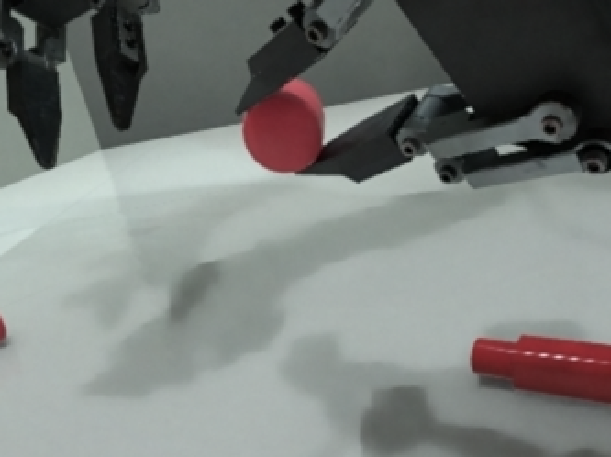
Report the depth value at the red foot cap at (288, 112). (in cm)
18.5 cm

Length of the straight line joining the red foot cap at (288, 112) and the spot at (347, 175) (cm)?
2.8 cm

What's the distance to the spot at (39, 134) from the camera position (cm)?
31.6 cm

